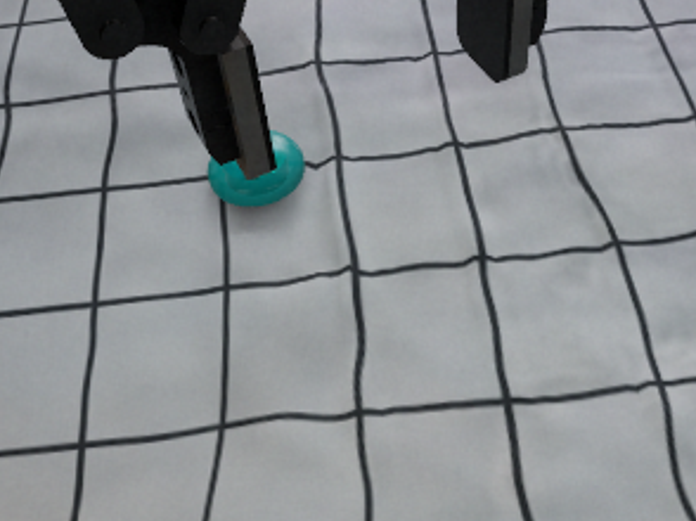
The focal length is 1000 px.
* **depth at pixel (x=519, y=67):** 24 centimetres
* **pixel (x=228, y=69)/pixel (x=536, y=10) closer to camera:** pixel (x=228, y=69)
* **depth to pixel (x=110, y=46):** 18 centimetres
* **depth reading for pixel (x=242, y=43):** 20 centimetres
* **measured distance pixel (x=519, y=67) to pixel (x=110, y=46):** 10 centimetres
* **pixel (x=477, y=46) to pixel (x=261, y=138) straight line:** 6 centimetres
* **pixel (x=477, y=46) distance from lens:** 24 centimetres
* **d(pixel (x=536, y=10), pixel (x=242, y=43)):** 7 centimetres
